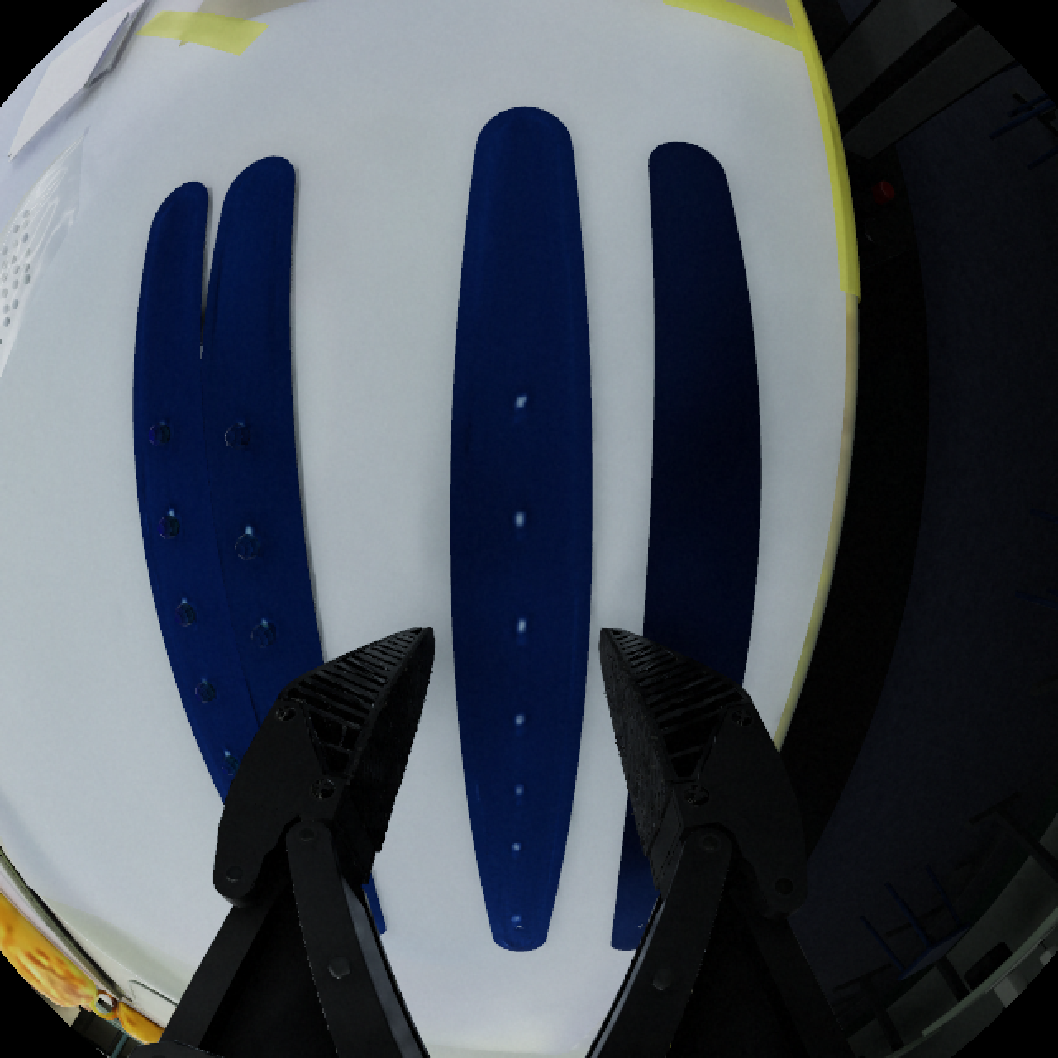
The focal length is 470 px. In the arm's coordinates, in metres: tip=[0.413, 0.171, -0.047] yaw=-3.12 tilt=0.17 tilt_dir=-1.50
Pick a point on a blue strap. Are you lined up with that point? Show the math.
Blue strap: at (519, 346)
Where the gripper would land: (517, 623)
Error right in the picture: about 0.000 m
Error up in the picture: about 0.089 m
Picture right, in the arm's axes = (cos(yaw), sin(yaw)) = (cos(-3.12), sin(-3.12)) = (-1.000, -0.022)
Picture up, in the arm's axes = (-sin(yaw), cos(yaw)) = (0.022, -1.000)
Move = error right * picture right + error up * picture up = 0.000 * (-1.000, -0.022) + 0.089 * (0.022, -1.000) = (0.002, -0.089) m
New position = tip + move = (0.413, 0.171) + (0.002, -0.089) = (0.415, 0.082) m
Length of the move = sqrt(0.002^2 + (-0.089)^2) = 0.089 m
Lined up (within 0.02 m)? 0.089 >= 0.02, so no
